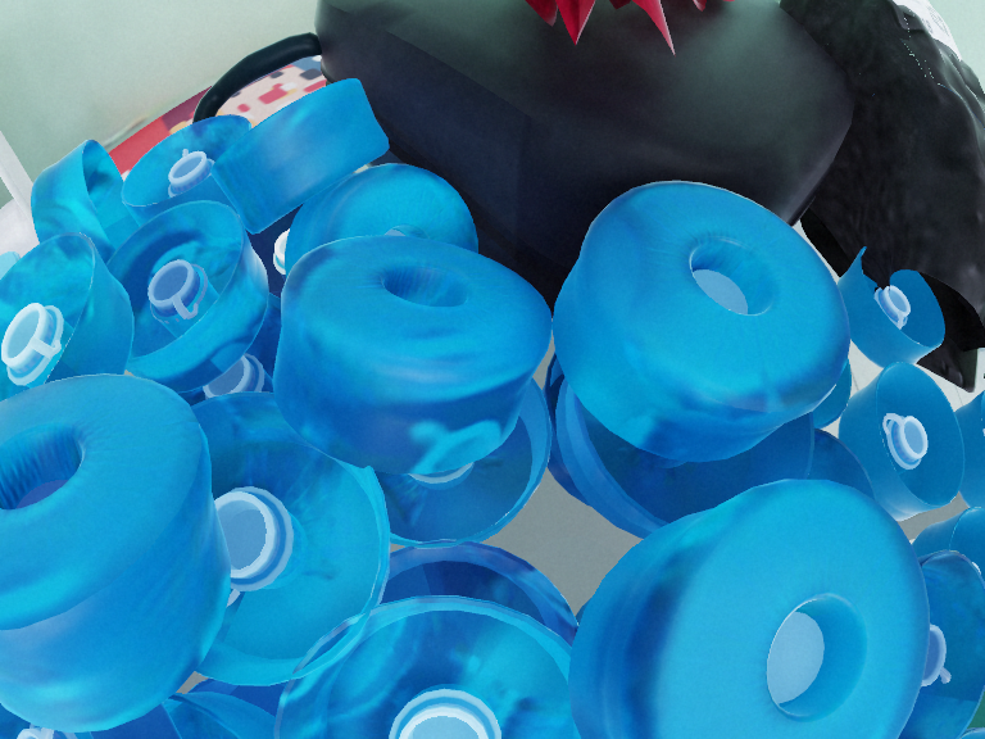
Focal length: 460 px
What's the grasp width for the blue cap at (398, 316)?
A) 10 centimeters
B) 5 centimeters
C) 22 centimeters
D) 2 centimeters
Answer: B)
What's the distance from my viewpoint to the blue cap at (398, 316)?
A) 14 centimeters
B) 8 centimeters
Answer: B)
